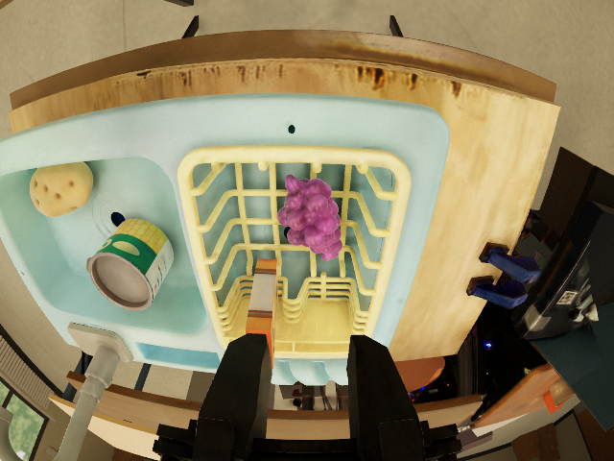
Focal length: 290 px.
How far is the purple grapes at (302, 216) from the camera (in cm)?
19.3
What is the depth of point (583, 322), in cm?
48.3
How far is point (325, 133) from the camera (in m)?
0.14
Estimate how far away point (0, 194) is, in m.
0.16
